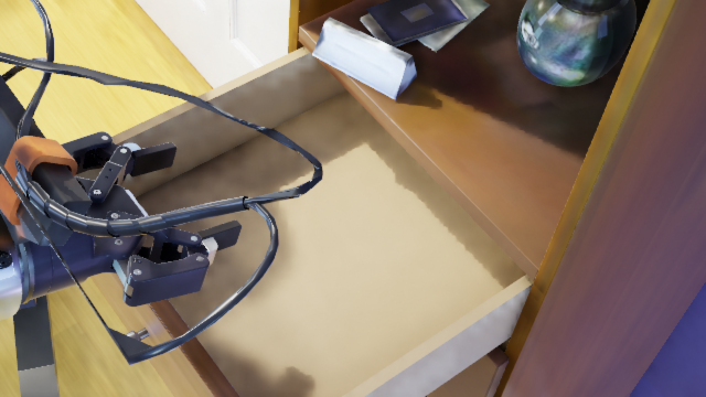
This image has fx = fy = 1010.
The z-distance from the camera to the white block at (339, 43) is 0.93 metres.
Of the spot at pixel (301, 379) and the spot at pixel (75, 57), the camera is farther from the spot at pixel (75, 57).
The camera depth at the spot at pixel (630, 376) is 1.39 metres.
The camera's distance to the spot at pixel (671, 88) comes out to 0.67 metres.
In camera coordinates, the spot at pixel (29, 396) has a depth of 1.75 metres.
